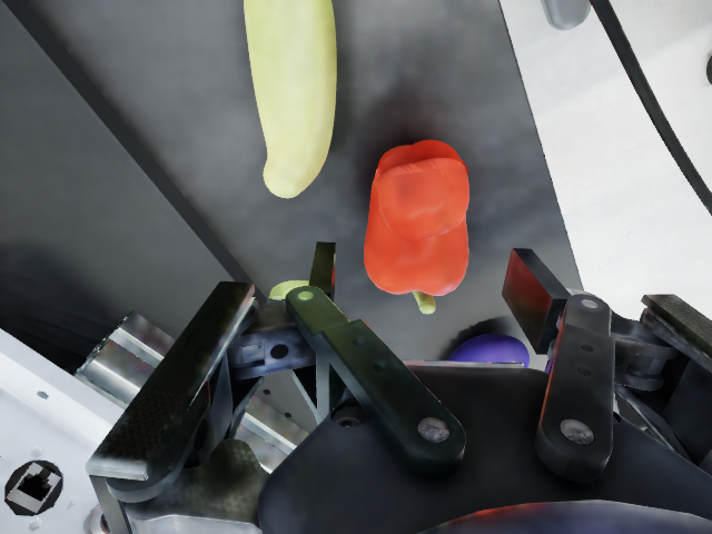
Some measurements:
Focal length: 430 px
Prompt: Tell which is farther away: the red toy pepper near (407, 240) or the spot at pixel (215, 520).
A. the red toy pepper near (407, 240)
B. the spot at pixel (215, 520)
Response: A

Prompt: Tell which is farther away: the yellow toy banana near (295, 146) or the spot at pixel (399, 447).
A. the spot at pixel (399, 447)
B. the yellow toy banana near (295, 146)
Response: B

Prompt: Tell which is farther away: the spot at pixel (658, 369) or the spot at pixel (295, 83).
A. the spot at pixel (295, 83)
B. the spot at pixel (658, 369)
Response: A

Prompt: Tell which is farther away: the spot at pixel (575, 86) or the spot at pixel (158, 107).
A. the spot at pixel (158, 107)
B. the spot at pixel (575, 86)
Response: B

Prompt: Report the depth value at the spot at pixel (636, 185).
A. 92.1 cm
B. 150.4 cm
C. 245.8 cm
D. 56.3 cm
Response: A

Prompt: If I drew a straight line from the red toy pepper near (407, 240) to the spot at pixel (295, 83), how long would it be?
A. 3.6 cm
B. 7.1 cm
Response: B

